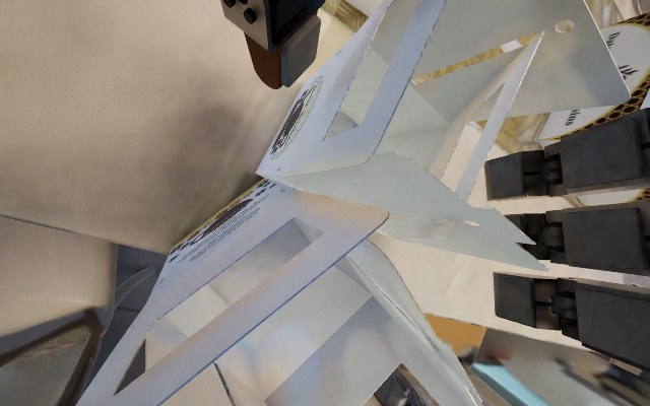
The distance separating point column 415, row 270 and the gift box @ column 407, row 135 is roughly 19 cm.
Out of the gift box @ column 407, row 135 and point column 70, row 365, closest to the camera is the gift box @ column 407, row 135.
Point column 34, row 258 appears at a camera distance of 38 cm.
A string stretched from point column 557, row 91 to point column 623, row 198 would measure 48 cm.
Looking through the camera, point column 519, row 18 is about 11 cm away.
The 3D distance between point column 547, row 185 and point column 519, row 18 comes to 10 cm.
